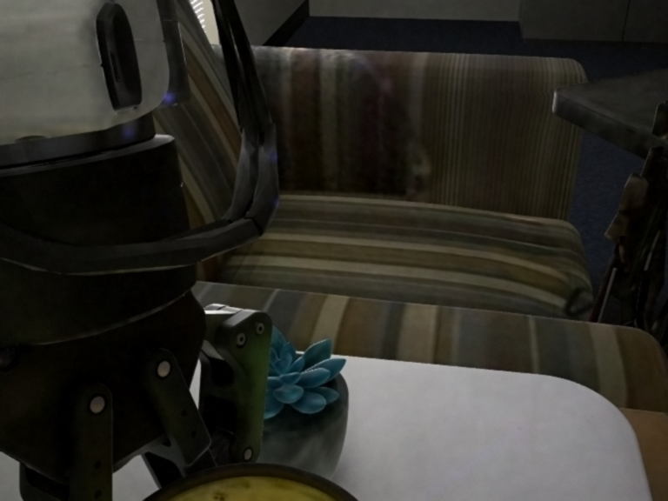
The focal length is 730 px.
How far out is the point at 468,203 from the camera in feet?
3.85

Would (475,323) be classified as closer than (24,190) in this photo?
No

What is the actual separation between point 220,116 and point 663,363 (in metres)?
0.71

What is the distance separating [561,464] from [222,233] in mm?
288

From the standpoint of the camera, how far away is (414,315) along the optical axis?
1.875ft

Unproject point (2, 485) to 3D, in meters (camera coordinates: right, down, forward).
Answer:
(-0.166, 0.118, 0.367)

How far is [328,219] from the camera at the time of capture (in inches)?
43.44

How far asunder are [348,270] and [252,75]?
75.6 cm

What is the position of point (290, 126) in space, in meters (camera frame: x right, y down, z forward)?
(-0.070, -0.197, 1.168)

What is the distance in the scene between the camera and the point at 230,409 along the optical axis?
0.938 ft

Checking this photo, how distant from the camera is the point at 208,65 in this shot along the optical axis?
1068 mm

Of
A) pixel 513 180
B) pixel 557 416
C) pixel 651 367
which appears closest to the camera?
pixel 557 416

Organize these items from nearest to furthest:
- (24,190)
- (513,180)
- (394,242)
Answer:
(24,190), (394,242), (513,180)

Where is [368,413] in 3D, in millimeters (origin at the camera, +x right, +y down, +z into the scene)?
(19, 90, 407)

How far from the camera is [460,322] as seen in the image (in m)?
0.56

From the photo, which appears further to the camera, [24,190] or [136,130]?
[136,130]

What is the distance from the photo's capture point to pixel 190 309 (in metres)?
0.25

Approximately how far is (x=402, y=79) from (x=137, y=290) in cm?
95.0

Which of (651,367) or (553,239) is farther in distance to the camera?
(553,239)

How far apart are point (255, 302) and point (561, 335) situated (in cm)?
23.7

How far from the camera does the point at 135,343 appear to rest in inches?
9.18

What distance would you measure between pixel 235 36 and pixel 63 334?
0.10 m

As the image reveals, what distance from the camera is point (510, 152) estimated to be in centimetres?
111.8
